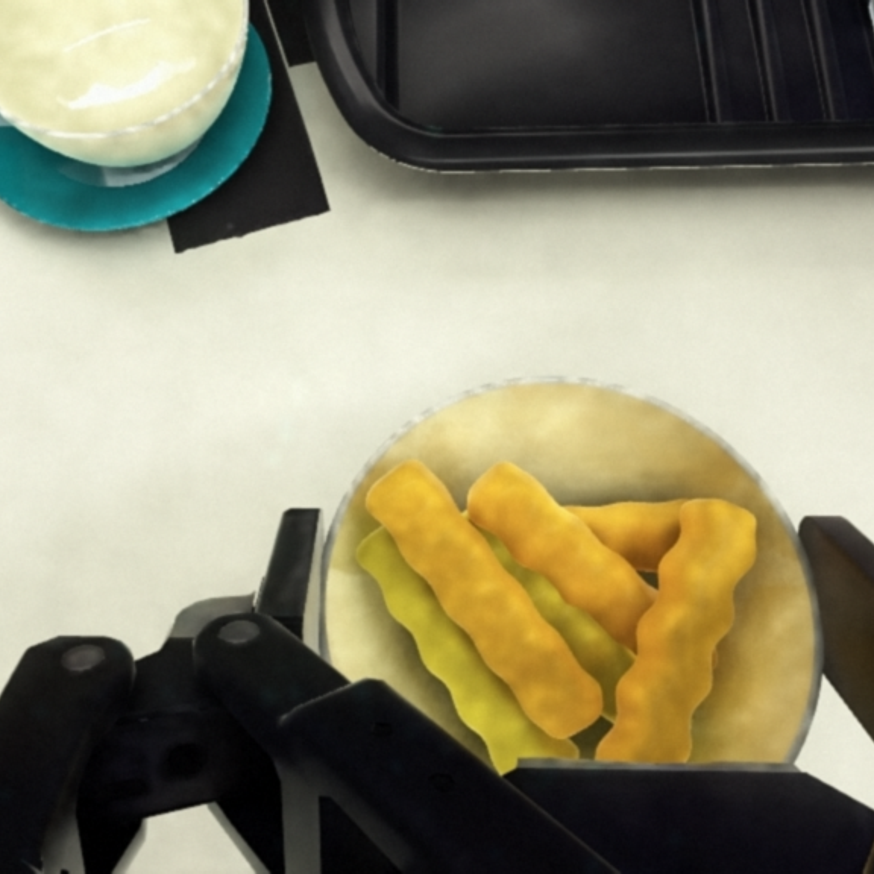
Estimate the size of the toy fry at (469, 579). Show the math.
Actual span ≈ 5.5 cm
Edge pixels: (386, 473), (584, 728)
Span in the image = √((584 − 386)² + (728 − 473)²) = 323 px
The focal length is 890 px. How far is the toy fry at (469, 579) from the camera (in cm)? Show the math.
Depth = focal length × actual span / span in the image = 890 × 5.5 / 323 = 15.2 cm
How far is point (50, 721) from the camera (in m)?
0.096
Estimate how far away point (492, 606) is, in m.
0.149
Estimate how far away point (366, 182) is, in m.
0.280
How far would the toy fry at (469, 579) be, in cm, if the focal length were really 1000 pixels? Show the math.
Depth = focal length × actual span / span in the image = 1000 × 5.5 / 323 = 17.0 cm
